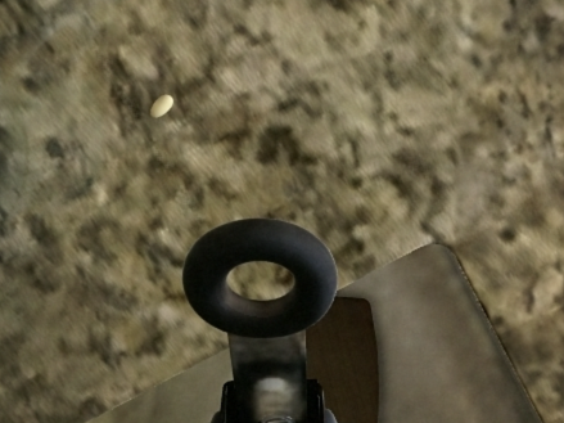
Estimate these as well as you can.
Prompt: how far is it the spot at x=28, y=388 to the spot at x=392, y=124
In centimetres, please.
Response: About 17.2 centimetres

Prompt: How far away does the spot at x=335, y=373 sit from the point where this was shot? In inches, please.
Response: About 16.5 inches

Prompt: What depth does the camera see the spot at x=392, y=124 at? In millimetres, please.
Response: About 232 millimetres

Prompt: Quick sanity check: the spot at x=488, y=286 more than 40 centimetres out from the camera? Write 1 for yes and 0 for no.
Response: 0

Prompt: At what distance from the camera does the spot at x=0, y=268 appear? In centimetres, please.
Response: About 25.1 centimetres

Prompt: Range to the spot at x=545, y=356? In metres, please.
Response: About 0.244 metres

